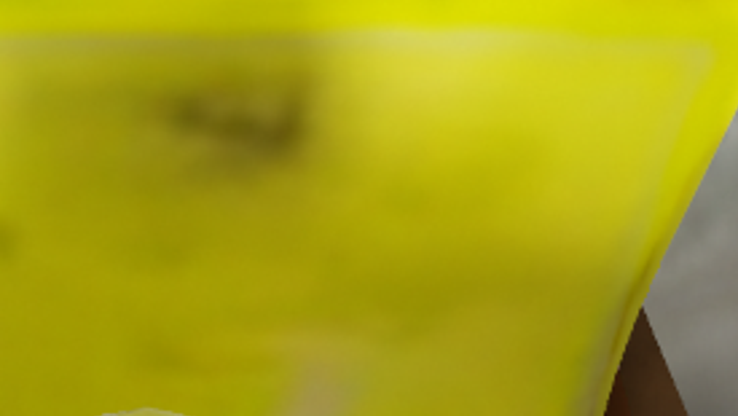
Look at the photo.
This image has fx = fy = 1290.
### Given pixel <688, 92> and pixel <358, 360>, return the one farther from the camera. Reply in plain English.
Between pixel <688, 92> and pixel <358, 360>, the greater distance from the camera belongs to pixel <358, 360>.

### Tell me the distance between the camera and pixel <567, 342>. (Unit: cm) Reply in plain English.
From the viewpoint of this photo, pixel <567, 342> is 12.5 cm away.

### Can you tell how far pixel <615, 194> is from the camera in cm? Reply in plain English.
Relative to the camera, pixel <615, 194> sits at a depth of 11.2 cm.

### At what distance from the camera does pixel <484, 296> appear in cm? Reply in plain English.
The camera sees pixel <484, 296> at a depth of 12.0 cm.

### how far pixel <358, 360> from pixel <108, 234>
(Unit: cm) Reply in plain English.
The segment joining pixel <358, 360> and pixel <108, 234> has a length of 2.8 cm.

### Along the viewing direction, how far away is pixel <108, 234> in cm? Reply in plain English.
The distance between the lens and pixel <108, 234> is 11.1 cm.

